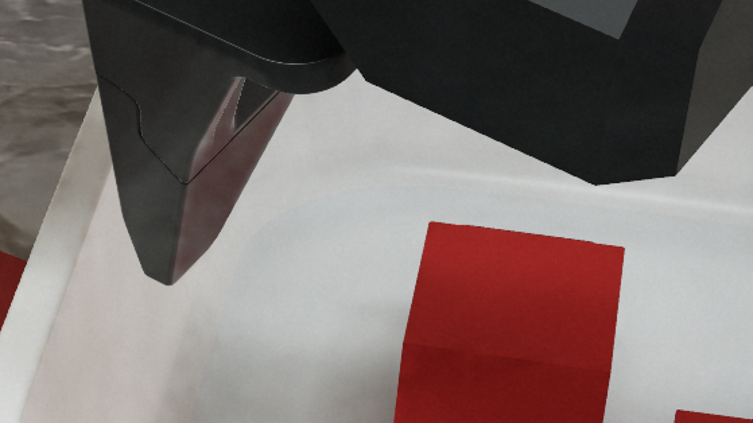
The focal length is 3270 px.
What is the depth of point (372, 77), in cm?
31.8
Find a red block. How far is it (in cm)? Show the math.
Position in the image: (535, 379)
Opposite edges: (400, 364), (607, 392)
Size in the image = √((607 - 400)² + (392 - 364)²) = 209 px
Real size ≈ 3.2 cm
Depth = focal length · real size / size in the image = 3270 · 3.2 / 209 = 50.1 cm
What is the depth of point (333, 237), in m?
0.588
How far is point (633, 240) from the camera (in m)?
0.591
